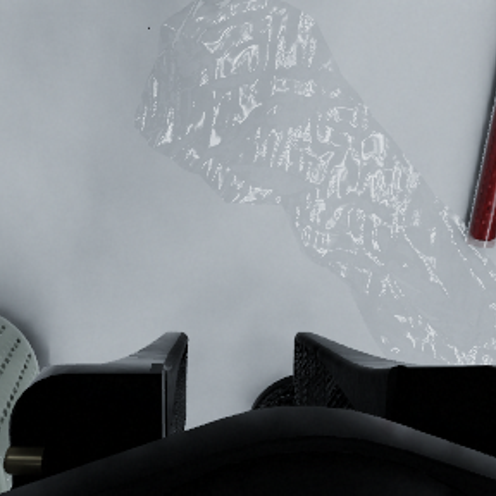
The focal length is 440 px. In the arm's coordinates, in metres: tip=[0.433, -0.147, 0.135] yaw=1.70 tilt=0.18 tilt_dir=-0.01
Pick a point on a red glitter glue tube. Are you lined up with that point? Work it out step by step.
Red glitter glue tube: at (489, 214)
Where the gripper would land: (226, 244)
Offset right in the image ≈ 0.140 m
Offset up in the image ≈ 0.023 m
Image right, in the arm's axes = (cos(yaw), sin(yaw)) = (cos(1.70), sin(1.70)) = (-0.129, 0.992)
Image up, in the arm's axes = (-sin(yaw), cos(yaw)) = (-0.992, -0.129)
Move = offset right * image right + offset up * image up = 0.140 * (-0.129, 0.992) + 0.023 * (-0.992, -0.129) = (-0.041, 0.136) m
Target = tip + move = (0.433, -0.147) + (-0.041, 0.136) = (0.392, -0.011) m
Length of the move = sqrt((-0.041)^2 + 0.136^2) = 0.142 m
Lined up (within 0.02 m)? 0.142 >= 0.02, so no
